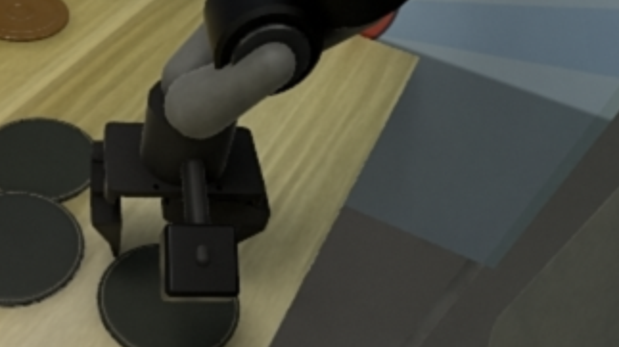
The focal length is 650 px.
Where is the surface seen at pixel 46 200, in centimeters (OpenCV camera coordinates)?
(-20.5, 2.0, 47.6)

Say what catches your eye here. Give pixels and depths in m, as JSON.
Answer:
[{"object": "brown disc", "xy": [27, 14], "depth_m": 0.654}]

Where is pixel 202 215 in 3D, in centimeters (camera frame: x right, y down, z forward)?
(-6.1, 2.4, 36.3)

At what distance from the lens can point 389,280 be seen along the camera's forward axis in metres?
1.549

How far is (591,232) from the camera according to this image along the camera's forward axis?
0.346m

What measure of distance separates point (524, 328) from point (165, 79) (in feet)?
0.764

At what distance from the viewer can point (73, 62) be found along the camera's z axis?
0.621 m

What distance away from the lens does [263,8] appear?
330 mm

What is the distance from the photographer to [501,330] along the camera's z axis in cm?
39.6

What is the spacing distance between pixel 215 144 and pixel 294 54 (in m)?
0.073

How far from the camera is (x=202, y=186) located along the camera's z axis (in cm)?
37.4

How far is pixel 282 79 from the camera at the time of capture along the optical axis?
0.339m

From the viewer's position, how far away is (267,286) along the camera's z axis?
1.614 feet
